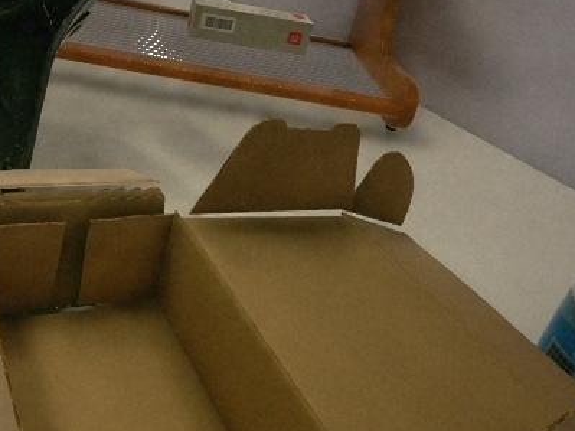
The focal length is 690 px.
the grey small box at 260,33 physical width ... 4 cm
the grey small box at 260,33 size along longest axis ... 11 cm
